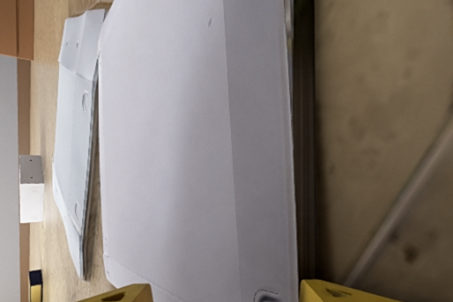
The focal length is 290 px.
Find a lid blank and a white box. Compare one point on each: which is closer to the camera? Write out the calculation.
Lid blank: pixel (187, 215), depth ≈ 14.1 cm
White box: pixel (33, 170), depth ≈ 116.3 cm
Depths: 14.1 < 116.3
Closer: lid blank
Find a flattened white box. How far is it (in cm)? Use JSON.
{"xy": [76, 121], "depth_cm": 38.9}
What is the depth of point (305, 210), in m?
0.099
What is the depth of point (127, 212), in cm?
22.1
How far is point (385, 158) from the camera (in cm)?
8.3
